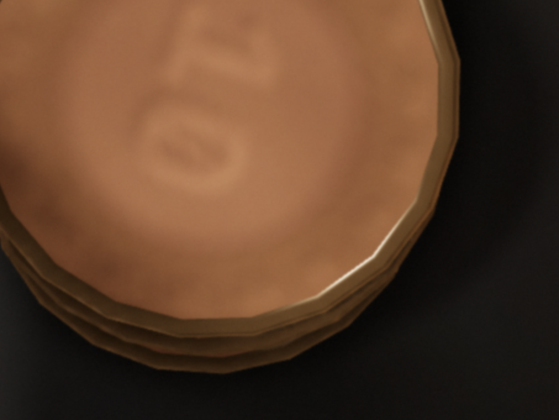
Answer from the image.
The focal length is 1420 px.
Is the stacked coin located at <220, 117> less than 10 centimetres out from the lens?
Yes.
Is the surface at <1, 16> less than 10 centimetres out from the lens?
Yes.
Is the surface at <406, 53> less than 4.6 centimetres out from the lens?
No.
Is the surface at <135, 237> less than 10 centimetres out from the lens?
Yes.
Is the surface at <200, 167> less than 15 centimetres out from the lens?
Yes.
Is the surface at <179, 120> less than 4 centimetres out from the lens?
No.
